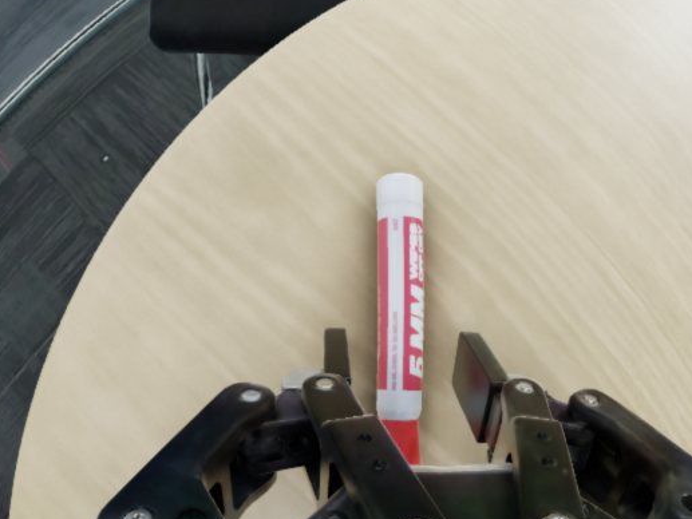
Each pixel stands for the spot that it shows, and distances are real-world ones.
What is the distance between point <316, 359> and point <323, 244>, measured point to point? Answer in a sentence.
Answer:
The estimated distance from point <323, 244> to point <316, 359> is 1.8 inches.
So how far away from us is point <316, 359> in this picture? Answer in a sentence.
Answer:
From the viewpoint of this photo, point <316, 359> is 7.5 inches away.
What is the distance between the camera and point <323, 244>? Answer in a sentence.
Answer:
Measured from the camera, point <323, 244> is 7.9 inches away.
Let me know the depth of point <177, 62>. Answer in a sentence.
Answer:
Point <177, 62> sits 42.2 inches from the camera.
